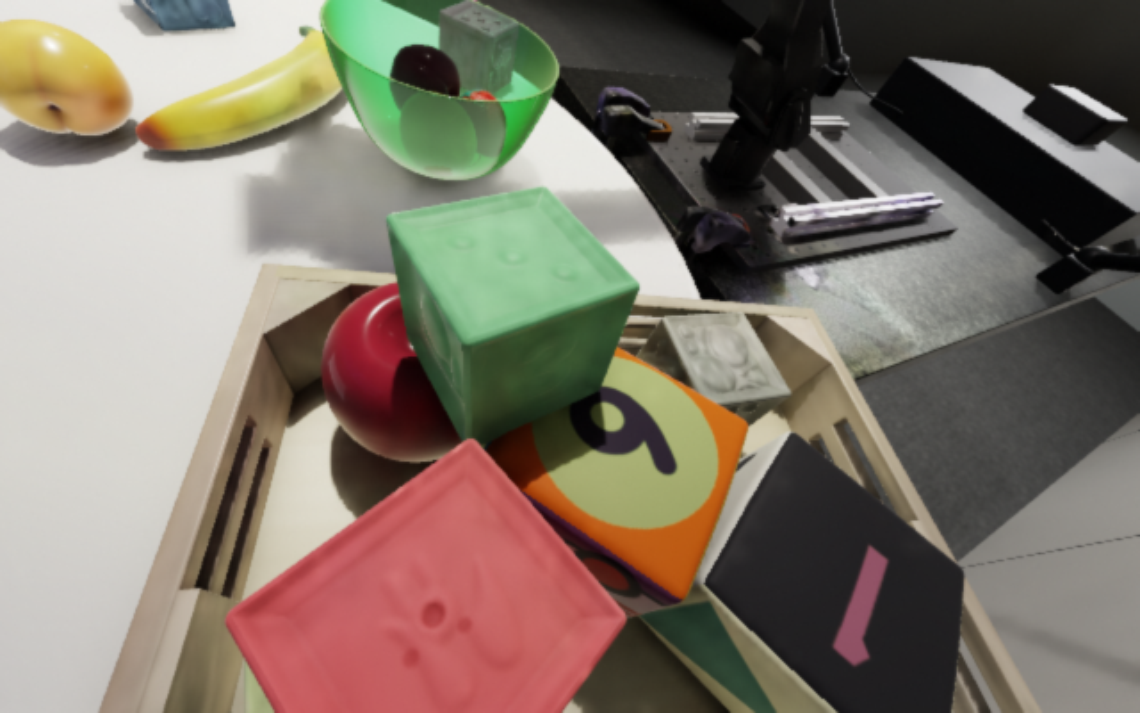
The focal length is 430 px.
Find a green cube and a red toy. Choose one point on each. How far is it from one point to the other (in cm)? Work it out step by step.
Green cube: at (503, 312), depth ≈ 11.0 cm
Red toy: at (428, 564), depth ≈ 9.0 cm
Offset across the image ≈ 5.6 cm
Depth offset = 11.0 − 9.0 = 2.0 cm
Total distance = √(offset across the image² + depth offset²) = √(5.6² + 2.0²) = 5.9 cm
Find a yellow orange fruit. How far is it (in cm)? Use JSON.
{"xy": [63, 68], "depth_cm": 23.5}
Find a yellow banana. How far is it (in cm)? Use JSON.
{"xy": [273, 93], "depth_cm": 29.6}
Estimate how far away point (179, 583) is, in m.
0.122
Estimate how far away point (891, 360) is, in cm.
46.8
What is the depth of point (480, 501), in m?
0.100
